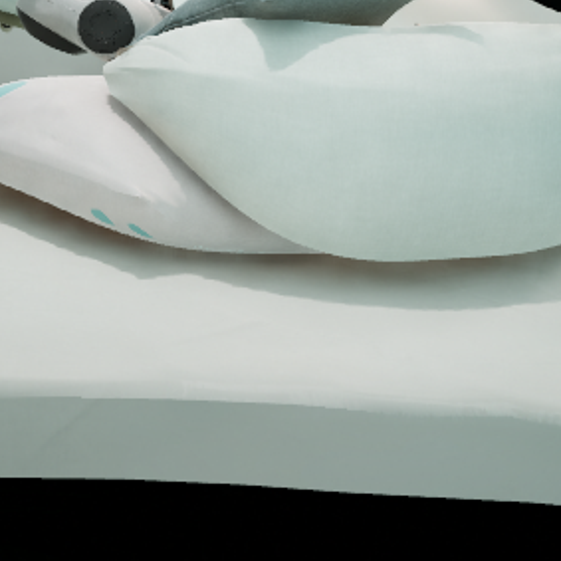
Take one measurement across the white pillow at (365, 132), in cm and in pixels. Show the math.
Physical size ≈ 26.9 cm
Edges: (363, 259), (367, 26)
Size in the image = sqrt((367 - 363)^2 + (259 - 26)^2) = 233 px
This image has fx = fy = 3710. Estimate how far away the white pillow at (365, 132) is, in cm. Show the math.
Depth = focal length * physical size / size in the image = 3710 * 26.9 / 233 = 428.3 cm
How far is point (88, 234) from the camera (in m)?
4.286
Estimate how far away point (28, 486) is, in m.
3.697
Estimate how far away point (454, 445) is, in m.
3.743
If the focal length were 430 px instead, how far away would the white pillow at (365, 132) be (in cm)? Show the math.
Depth = focal length * physical size / size in the image = 430 * 26.9 / 233 = 49.6 cm
